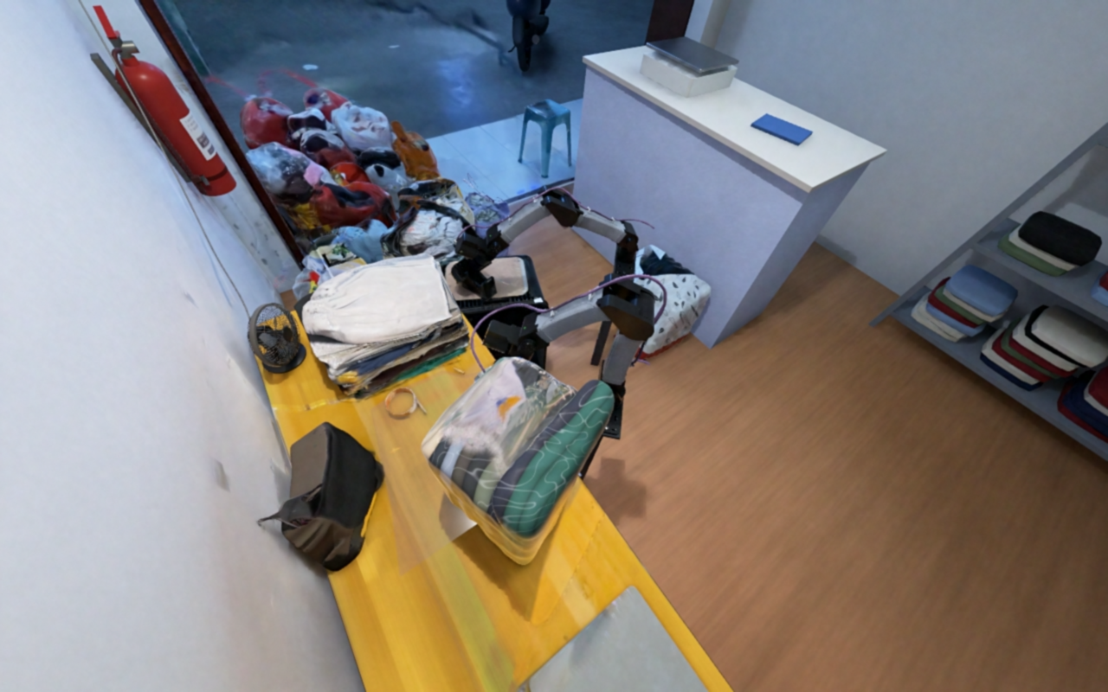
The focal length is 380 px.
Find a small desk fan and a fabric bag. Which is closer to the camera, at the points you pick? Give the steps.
Small desk fan: pixel (291, 355), depth ≈ 105.7 cm
Fabric bag: pixel (331, 534), depth ≈ 74.9 cm
Compare the depths: 74.9 < 105.7
Answer: fabric bag
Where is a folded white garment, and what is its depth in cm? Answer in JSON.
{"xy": [413, 293], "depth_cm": 100.2}
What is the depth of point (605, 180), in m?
2.21
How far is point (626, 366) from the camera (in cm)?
88.8
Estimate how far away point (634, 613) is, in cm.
78.8
